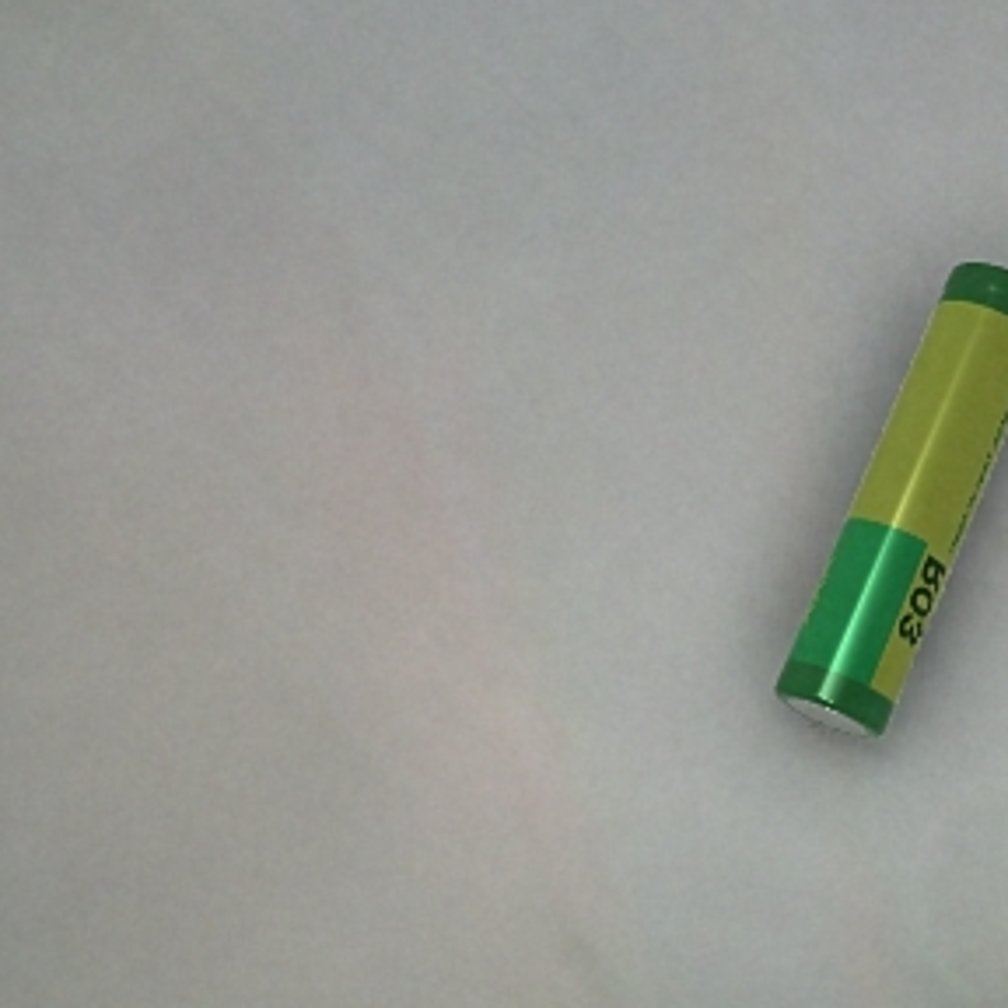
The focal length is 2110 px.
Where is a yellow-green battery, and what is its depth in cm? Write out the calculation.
Position in the image: (918, 498)
Endpoints: (864, 476), (972, 520)
Size in the image = sqrt((972 - 864)**2 + (520 - 476)**2) = 117 px
Real size ~ 1.0 cm
Depth = focal length * real size / size in the image = 2110 * 1.0 / 117 = 18.0 cm
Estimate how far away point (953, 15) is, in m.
0.204
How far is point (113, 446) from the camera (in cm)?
19.4
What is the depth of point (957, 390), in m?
0.182
